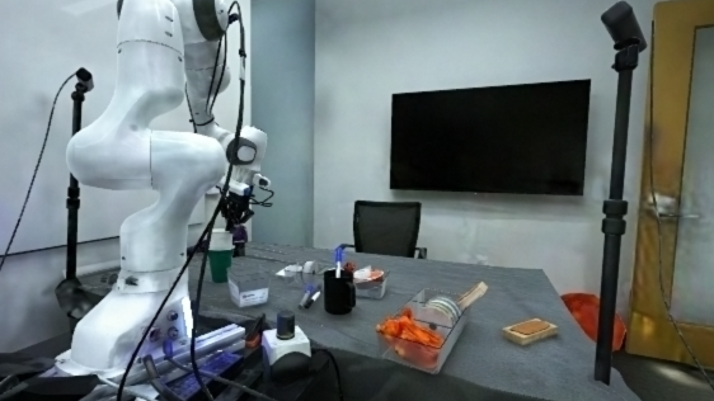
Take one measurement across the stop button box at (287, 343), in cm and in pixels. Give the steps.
Physical size ≈ 11.9 cm
Edge pixels: (279, 311), (295, 376)
Size in pixels = sqrt((295 - 279)^2 + (376 - 311)^2) = 67 px
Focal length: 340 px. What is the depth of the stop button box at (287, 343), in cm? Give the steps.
Distance = focal length * physical size / size in pixels = 340 * 11.9 / 67 = 60.4 cm
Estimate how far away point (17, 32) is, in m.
1.032
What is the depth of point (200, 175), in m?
0.614
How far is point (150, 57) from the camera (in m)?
0.579
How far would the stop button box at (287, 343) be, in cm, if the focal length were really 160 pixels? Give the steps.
Distance = focal length * physical size / size in pixels = 160 * 11.9 / 67 = 28.4 cm
